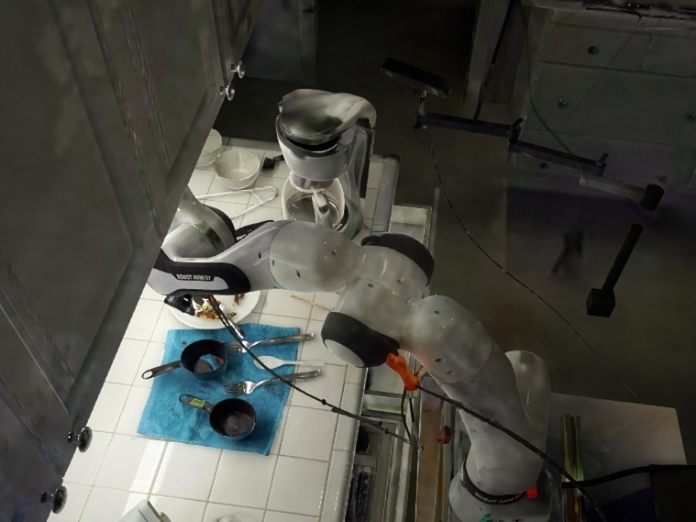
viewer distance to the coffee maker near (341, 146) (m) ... 1.64
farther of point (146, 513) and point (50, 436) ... point (146, 513)
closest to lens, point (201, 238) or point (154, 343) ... point (201, 238)
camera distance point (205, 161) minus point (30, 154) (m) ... 1.18
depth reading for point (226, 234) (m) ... 1.27
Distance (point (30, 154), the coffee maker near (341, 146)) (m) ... 1.00
